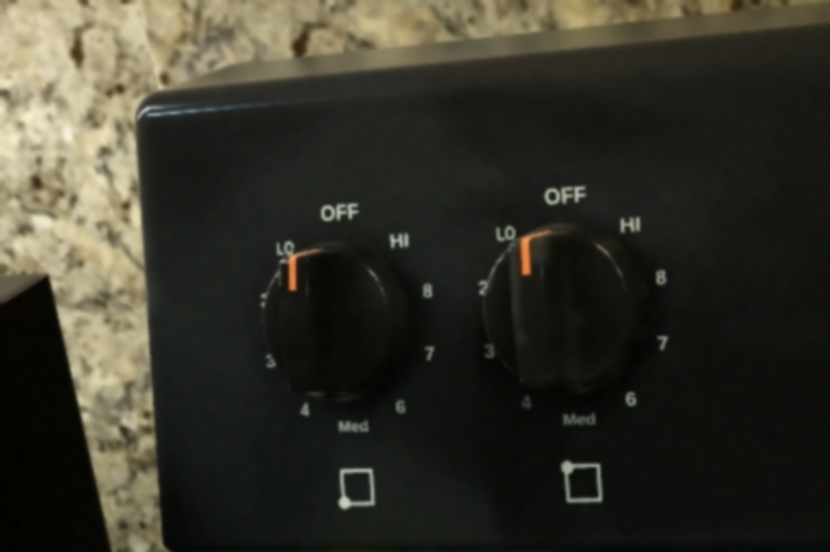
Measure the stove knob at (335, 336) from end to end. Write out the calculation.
Real size ≈ 4.7 cm
Endpoints: (335, 241), (335, 400)
Size in the image = 400 - 241 = 159 px
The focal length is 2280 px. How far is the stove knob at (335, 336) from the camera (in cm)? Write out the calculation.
Distance = focal length × real size / size in the image = 2280 × 4.7 / 159 = 67.4 cm
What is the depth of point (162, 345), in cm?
70.8
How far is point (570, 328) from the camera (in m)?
0.63
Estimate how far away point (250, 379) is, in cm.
69.6
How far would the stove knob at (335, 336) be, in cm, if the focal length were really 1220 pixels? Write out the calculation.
Distance = focal length × real size / size in the image = 1220 × 4.7 / 159 = 36.1 cm
